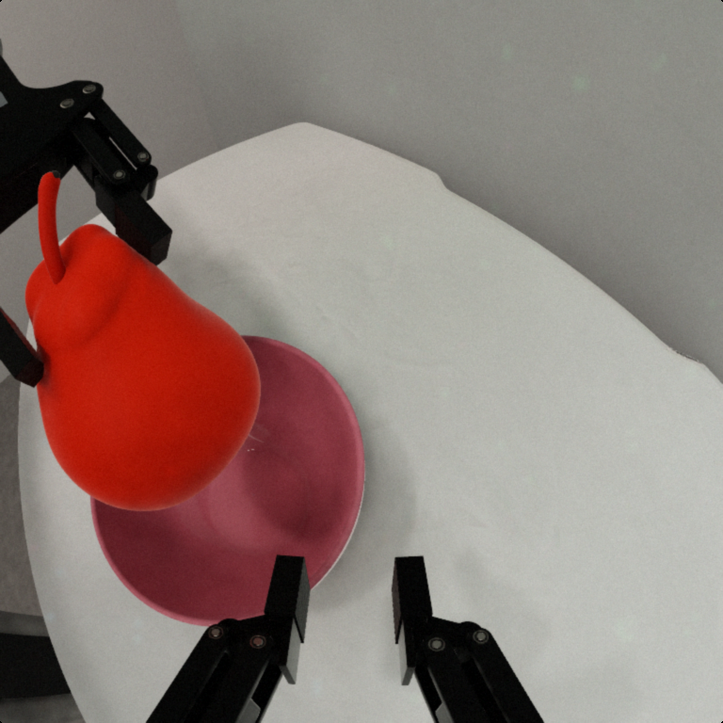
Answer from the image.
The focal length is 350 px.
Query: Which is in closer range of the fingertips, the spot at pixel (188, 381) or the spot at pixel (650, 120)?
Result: the spot at pixel (188, 381)
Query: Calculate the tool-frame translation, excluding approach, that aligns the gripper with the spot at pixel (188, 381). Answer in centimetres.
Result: left by 4.1 cm and up by 5.6 cm
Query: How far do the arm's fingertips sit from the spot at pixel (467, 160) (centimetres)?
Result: approximately 43.7 cm
